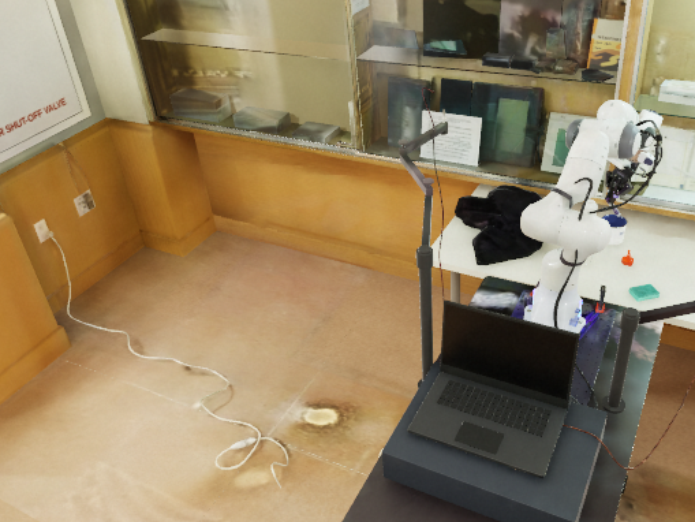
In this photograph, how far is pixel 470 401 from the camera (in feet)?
6.130

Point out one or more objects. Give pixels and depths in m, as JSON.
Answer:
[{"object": "black cloth", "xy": [505, 208], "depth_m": 2.778}, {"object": "laptop", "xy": [518, 413], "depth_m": 1.822}]

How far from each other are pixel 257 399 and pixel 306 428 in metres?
0.310

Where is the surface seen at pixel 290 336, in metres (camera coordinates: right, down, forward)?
(-0.297, 0.392, 3.640)

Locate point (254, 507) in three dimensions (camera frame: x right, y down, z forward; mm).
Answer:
(-370, 982, 2808)

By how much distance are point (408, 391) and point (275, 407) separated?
2.037ft

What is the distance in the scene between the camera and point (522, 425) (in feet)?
5.868

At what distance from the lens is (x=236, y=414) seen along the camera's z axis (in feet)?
10.592

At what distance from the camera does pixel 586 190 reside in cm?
198.0

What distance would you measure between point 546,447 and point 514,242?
3.745 feet

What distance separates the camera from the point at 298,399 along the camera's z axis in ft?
10.723

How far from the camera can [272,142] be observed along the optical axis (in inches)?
138.90

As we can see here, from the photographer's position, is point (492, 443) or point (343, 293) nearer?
point (492, 443)

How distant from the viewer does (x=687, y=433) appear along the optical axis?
2896 millimetres

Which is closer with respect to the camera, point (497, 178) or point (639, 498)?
point (639, 498)

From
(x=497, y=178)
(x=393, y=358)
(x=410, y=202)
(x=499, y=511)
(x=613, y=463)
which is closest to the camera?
(x=499, y=511)

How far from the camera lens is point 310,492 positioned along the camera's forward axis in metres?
2.841

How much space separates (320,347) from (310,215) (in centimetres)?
89.0
